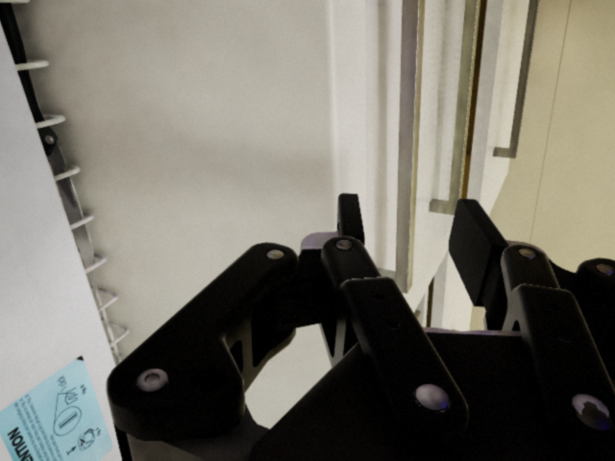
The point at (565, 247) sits 1.008 m from the camera.
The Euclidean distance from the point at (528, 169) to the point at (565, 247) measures 0.196 m.
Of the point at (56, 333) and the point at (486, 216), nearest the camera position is the point at (486, 216).
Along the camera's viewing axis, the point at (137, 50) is 0.254 m out.
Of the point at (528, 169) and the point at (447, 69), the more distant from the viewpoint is the point at (528, 169).
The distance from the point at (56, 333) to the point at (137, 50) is 0.189 m.
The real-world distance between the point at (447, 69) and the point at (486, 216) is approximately 0.374 m.
